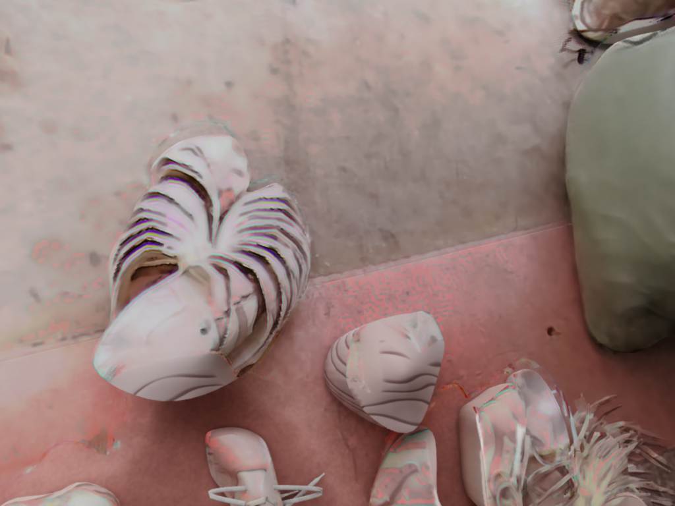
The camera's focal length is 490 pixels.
range to the spot at <626, 439>: 92.5cm.
Euclidean distance the grooved rounded block located at <357, 373> to the spot at <585, 105>: 82.8cm.
the spot at <182, 302> distance from the spot at <405, 347>: 34.7cm.
farther of the spot at <210, 354> and the spot at <231, 209>: The spot at <231, 209>.
the grooved rounded block located at <357, 373> range from camera: 75.6cm.
